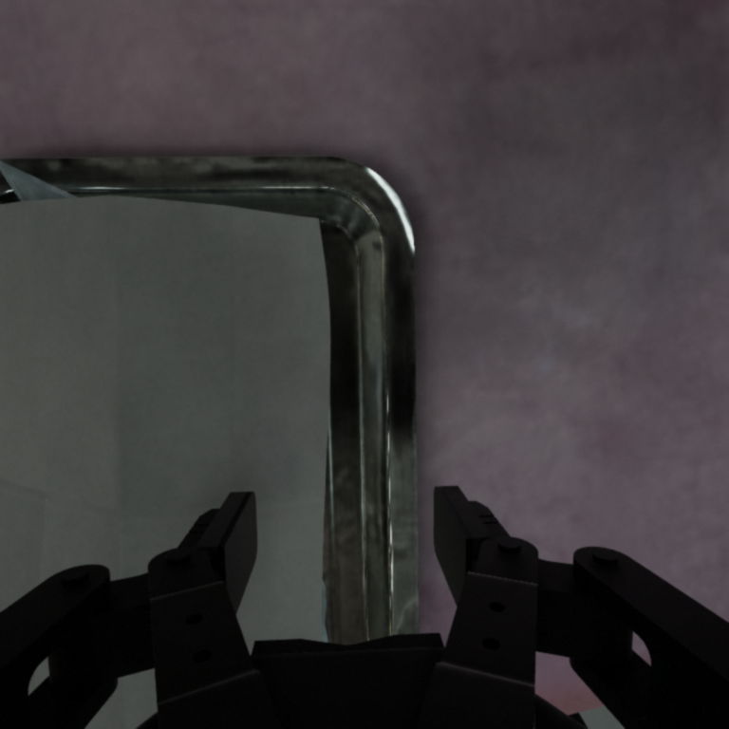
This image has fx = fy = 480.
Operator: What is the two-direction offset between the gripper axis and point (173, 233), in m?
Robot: 0.057 meters to the left, then 0.090 meters up
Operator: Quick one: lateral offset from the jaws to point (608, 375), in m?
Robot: 0.123 meters to the right
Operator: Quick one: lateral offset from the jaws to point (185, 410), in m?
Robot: 0.056 meters to the left
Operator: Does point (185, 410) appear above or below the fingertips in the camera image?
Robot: above
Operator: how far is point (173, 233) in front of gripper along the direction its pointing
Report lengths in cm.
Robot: 2.9 centimeters
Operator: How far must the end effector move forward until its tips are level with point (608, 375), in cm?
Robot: 7.6 centimeters
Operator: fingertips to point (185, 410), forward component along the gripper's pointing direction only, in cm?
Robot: 2.8 centimeters
